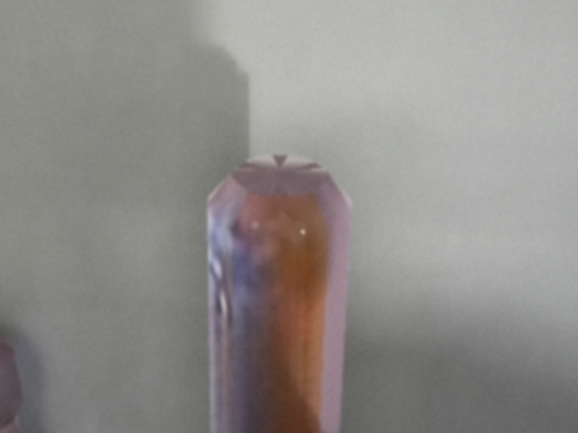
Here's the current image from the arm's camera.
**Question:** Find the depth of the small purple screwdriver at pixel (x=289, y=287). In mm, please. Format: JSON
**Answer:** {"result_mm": 87}

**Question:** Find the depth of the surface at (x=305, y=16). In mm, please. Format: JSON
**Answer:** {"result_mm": 100}

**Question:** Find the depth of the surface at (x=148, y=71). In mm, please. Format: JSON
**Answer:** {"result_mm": 102}

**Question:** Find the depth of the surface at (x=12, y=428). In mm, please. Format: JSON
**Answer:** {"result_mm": 116}

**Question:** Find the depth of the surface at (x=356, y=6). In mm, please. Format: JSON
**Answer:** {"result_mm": 99}

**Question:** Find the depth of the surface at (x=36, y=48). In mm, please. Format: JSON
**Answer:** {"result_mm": 101}

